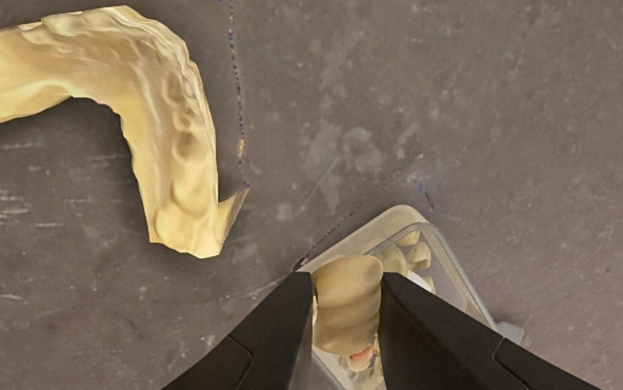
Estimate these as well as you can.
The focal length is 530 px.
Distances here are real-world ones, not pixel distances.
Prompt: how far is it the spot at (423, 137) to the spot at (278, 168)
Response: The Euclidean distance from the spot at (423, 137) to the spot at (278, 168) measures 42 mm.

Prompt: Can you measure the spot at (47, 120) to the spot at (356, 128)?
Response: The Euclidean distance from the spot at (47, 120) to the spot at (356, 128) measures 79 mm.

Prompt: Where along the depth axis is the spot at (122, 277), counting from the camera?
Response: Along the camera's viewing axis, the spot at (122, 277) is 149 mm out.

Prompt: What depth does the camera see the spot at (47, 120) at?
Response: Along the camera's viewing axis, the spot at (47, 120) is 132 mm out.

